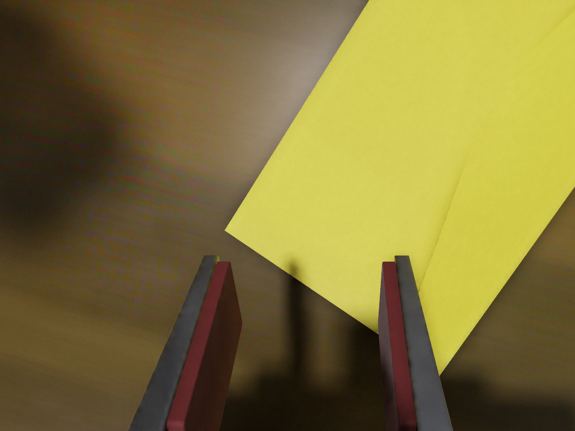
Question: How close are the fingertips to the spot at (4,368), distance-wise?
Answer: around 18.7cm

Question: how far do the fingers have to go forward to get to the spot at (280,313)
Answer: around 5.3cm

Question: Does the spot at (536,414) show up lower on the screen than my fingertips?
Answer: yes

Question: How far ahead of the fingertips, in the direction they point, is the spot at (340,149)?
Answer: around 8.6cm

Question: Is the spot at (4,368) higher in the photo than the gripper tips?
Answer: no

